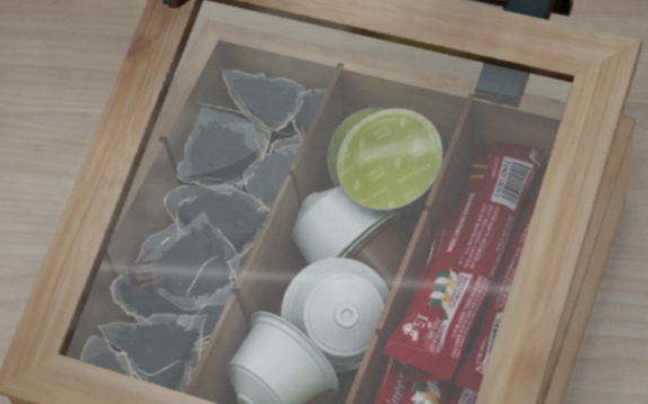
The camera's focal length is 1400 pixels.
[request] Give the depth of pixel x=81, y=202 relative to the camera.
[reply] 0.638 m
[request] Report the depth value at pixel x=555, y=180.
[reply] 0.597 m
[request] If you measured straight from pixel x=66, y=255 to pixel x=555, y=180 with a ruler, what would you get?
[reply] 0.220 m
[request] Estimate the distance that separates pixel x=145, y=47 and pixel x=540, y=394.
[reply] 0.245 m
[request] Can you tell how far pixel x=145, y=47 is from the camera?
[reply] 0.658 m
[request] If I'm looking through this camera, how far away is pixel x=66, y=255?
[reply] 0.631 m
